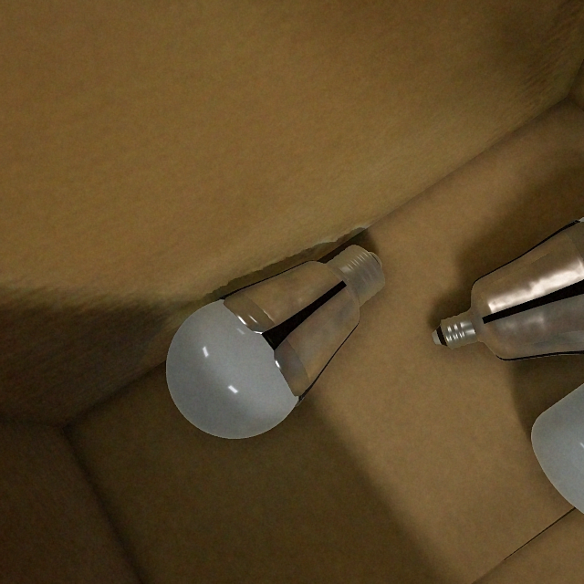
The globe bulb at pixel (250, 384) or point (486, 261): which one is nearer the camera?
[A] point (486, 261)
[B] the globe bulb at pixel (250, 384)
B
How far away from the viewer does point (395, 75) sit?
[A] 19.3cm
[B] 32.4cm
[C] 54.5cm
A
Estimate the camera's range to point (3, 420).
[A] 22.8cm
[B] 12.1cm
A
